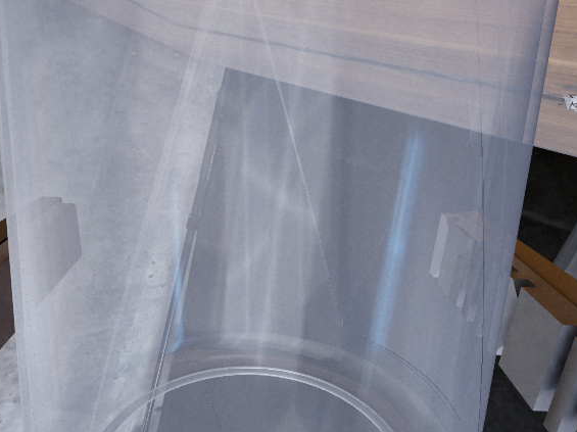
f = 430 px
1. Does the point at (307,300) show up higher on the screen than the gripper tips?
no
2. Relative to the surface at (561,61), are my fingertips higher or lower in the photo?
lower
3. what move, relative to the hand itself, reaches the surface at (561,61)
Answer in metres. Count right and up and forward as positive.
+0.158, +0.026, +0.170
